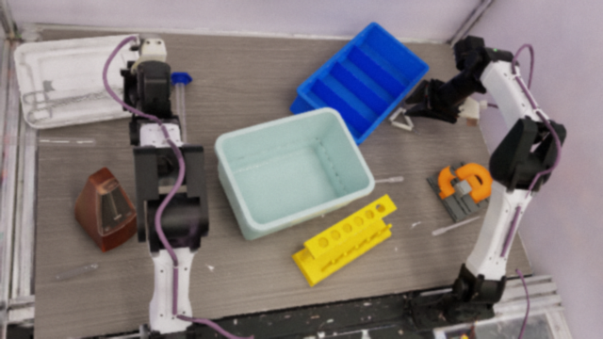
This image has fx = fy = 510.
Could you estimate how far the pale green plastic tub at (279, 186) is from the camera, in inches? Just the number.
45.4
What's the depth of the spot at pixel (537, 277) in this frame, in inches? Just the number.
49.0
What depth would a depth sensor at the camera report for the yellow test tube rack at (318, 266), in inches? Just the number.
42.7
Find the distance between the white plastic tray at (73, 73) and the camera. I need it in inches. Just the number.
44.8
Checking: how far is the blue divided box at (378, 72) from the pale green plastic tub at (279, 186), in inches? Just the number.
16.9
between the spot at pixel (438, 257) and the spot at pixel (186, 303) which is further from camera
spot at pixel (438, 257)
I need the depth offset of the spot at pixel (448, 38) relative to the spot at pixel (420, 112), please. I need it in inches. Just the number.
13.0
